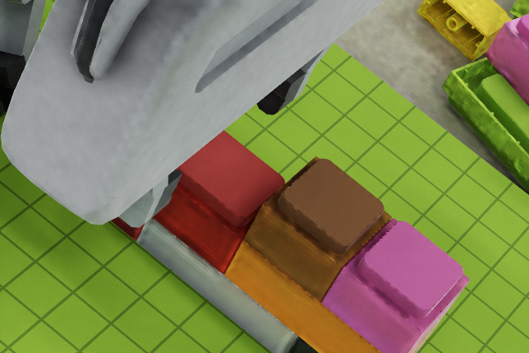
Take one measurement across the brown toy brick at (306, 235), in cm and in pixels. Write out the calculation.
Physical size: about 3.7 cm
Edge pixels: (279, 269), (353, 179)
Size in pixels = sqrt((353 - 279)^2 + (269 - 179)^2) = 117 px
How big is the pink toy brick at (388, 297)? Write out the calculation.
Physical size: about 3.7 cm
Edge pixels: (359, 334), (433, 242)
Size in pixels = sqrt((433 - 359)^2 + (334 - 242)^2) = 118 px
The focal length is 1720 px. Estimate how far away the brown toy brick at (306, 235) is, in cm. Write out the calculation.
Distance from the camera = focal length * physical size / size in pixels = 1720 * 3.7 / 117 = 54.4 cm
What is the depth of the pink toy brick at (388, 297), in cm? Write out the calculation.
Distance from the camera = focal length * physical size / size in pixels = 1720 * 3.7 / 118 = 53.9 cm
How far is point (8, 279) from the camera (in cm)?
54.6
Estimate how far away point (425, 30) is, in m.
0.709
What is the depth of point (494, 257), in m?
0.633
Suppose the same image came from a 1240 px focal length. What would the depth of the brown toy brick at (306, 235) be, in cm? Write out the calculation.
Distance from the camera = focal length * physical size / size in pixels = 1240 * 3.7 / 117 = 39.2 cm
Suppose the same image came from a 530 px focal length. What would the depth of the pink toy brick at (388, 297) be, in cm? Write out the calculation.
Distance from the camera = focal length * physical size / size in pixels = 530 * 3.7 / 118 = 16.6 cm
